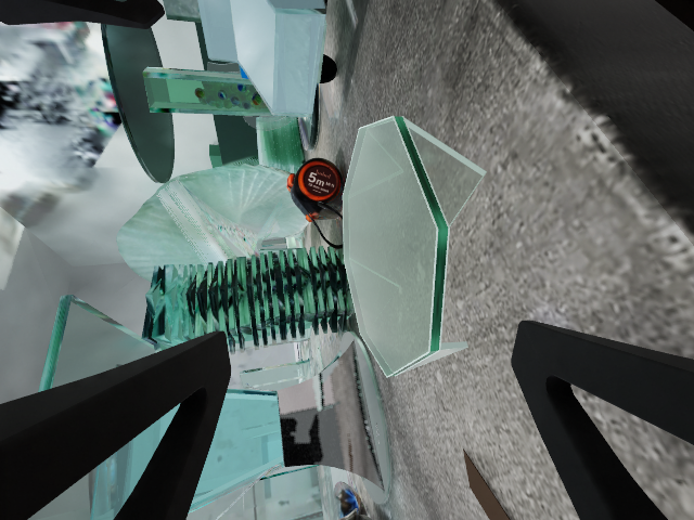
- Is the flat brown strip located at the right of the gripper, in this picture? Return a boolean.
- true
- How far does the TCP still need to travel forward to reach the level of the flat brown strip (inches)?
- 1.5 inches
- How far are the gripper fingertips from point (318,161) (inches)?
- 13.3 inches
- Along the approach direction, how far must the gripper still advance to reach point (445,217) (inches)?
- 2.0 inches
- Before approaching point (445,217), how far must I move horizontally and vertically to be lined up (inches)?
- right 1.3 inches, then up 0.9 inches
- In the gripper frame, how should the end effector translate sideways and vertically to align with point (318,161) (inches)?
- left 1.6 inches, then up 1.0 inches
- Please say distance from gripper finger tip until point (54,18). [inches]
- 8.3 inches
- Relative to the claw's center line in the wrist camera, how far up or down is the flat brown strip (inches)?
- down 5.1 inches
